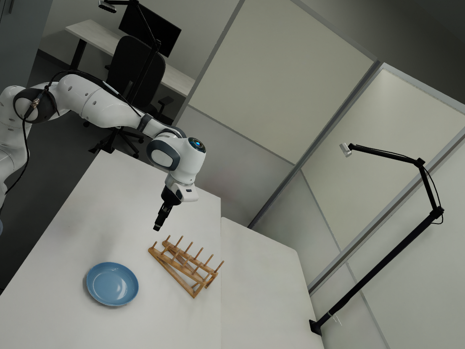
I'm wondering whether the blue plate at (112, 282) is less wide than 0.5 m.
Yes
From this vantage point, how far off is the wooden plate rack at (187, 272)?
Approximately 1.50 m
